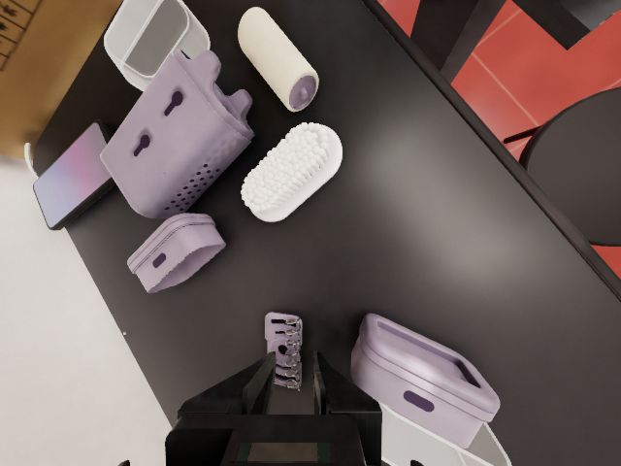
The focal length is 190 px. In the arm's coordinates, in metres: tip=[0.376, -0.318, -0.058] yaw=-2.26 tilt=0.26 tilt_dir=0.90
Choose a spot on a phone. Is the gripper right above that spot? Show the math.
Phone: at (67, 180)
Spot straight below the gripper: (300, 346)
Gap right in the picture ≈ -0.281 m
Gap up in the picture ≈ 0.157 m
Picture right, in the arm's axes = (cos(yaw), sin(yaw)) = (cos(-2.26), sin(-2.26)) = (-0.636, -0.772)
Picture up, in the arm's axes = (-sin(yaw), cos(yaw)) = (0.772, -0.636)
Move = gap right * picture right + gap up * picture up = -0.281 * (-0.636, -0.772) + 0.157 * (0.772, -0.636) = (0.300, 0.117) m
Goal = tip + move = (0.376, -0.318) + (0.300, 0.117) = (0.676, -0.201) m
Distance to move = sqrt(0.300^2 + 0.117^2) = 0.322 m
Lined up (within 0.02 m)? 0.322 >= 0.02, so no
